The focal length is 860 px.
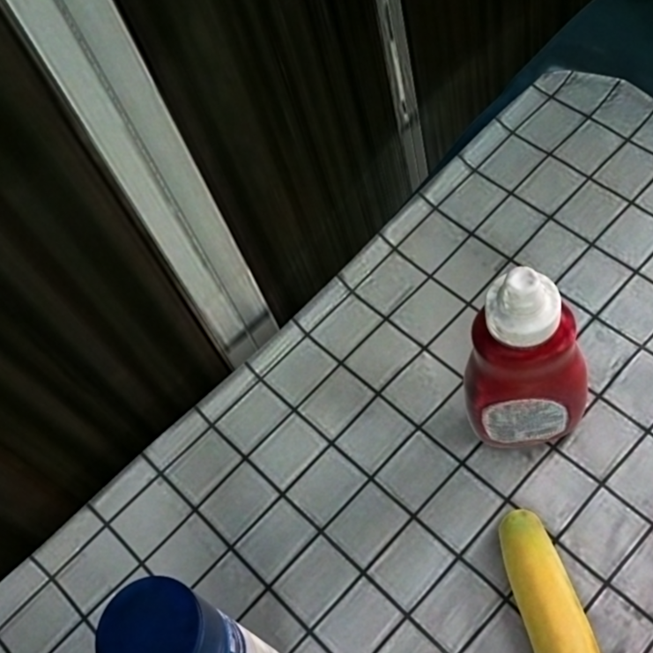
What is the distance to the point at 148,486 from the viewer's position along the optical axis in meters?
0.599

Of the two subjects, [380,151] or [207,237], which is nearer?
[207,237]

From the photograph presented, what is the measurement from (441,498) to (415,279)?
168 mm

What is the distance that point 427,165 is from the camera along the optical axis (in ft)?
4.014

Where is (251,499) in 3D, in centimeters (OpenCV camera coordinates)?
(-5.0, 11.5, 58.5)

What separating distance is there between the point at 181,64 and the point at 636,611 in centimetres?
44.5

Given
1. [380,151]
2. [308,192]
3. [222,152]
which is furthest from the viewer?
[380,151]

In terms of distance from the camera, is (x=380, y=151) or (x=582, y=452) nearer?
(x=582, y=452)

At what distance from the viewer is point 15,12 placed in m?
0.449

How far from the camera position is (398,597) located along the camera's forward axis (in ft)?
1.755

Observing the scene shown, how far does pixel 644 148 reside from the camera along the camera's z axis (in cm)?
65.8

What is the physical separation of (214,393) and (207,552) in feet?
0.361

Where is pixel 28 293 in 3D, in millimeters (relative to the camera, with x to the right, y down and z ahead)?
(-192, -21, 565)

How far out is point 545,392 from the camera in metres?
0.491

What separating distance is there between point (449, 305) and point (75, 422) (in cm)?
29.7

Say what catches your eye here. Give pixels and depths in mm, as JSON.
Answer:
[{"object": "red bottle", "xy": [530, 394], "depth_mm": 490}, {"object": "yellow banana", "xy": [535, 567], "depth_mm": 496}]

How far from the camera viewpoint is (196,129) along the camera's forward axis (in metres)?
0.609

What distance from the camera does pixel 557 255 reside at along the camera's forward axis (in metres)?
0.629
